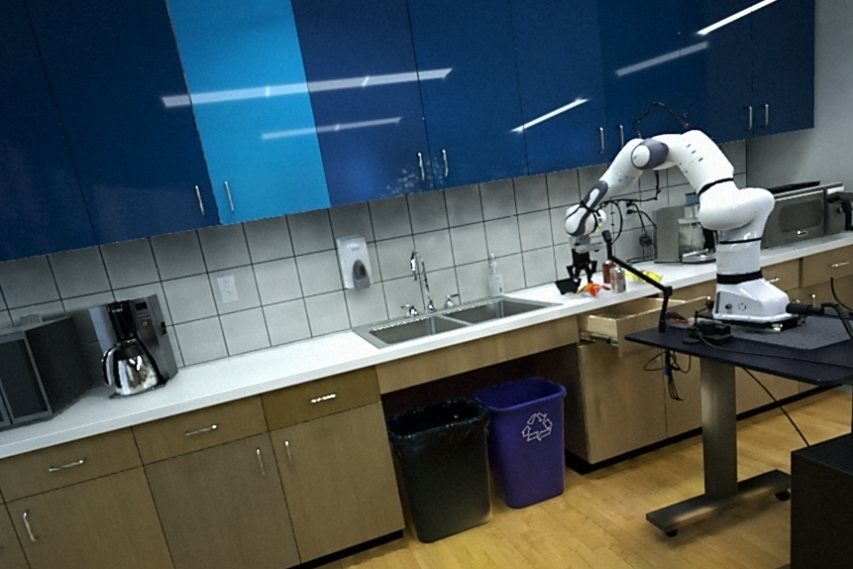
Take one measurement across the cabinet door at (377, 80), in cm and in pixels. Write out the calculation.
Physical size ≈ 45.3 cm
Edges: (308, 92), (417, 74)
Size in the image = sqrt((417 - 308)^2 + (92 - 74)^2) = 110 px
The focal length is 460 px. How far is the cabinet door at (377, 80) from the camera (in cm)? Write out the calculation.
Depth = focal length * physical size / size in the image = 460 * 45.3 / 110 = 189.4 cm
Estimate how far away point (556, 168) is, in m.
2.10
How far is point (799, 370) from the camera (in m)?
1.12
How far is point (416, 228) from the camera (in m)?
2.35
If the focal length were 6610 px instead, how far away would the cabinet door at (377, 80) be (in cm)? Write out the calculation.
Depth = focal length * physical size / size in the image = 6610 * 45.3 / 110 = 2722.1 cm
